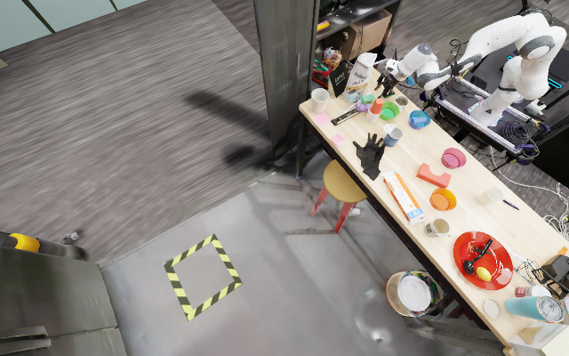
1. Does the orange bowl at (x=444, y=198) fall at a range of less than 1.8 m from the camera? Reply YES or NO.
YES
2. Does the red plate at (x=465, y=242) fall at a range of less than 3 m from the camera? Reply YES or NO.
YES
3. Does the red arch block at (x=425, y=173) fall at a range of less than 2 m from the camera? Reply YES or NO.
YES
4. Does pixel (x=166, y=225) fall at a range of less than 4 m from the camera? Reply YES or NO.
YES
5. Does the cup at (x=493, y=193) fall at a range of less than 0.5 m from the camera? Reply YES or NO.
NO
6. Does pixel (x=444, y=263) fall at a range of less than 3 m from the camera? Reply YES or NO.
YES
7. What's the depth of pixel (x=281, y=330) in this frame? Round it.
1.9 m
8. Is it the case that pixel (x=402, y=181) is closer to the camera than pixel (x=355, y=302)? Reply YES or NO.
YES
